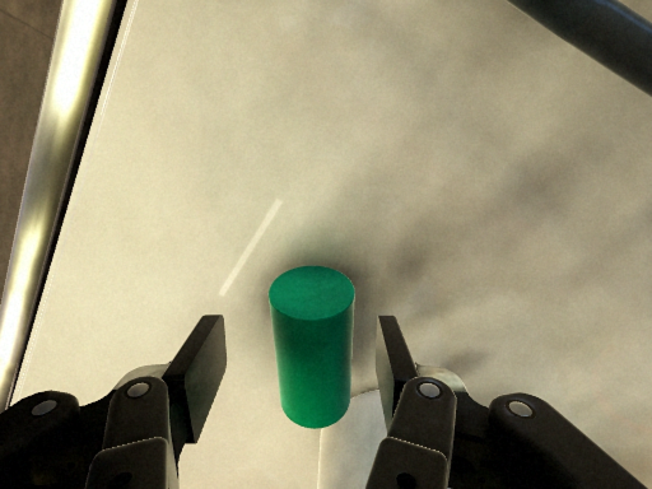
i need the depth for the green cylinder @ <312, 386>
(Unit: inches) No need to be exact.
It's about 5 inches away.

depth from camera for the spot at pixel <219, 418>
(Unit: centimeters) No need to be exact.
Roughly 20 centimeters from the viewpoint.

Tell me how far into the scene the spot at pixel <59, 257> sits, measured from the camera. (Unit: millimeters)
Estimated at 147 millimeters.

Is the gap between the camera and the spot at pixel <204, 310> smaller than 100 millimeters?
no

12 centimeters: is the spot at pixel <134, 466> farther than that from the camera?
no

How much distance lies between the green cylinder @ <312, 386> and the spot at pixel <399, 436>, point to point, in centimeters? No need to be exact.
Best guess: 7 centimeters.

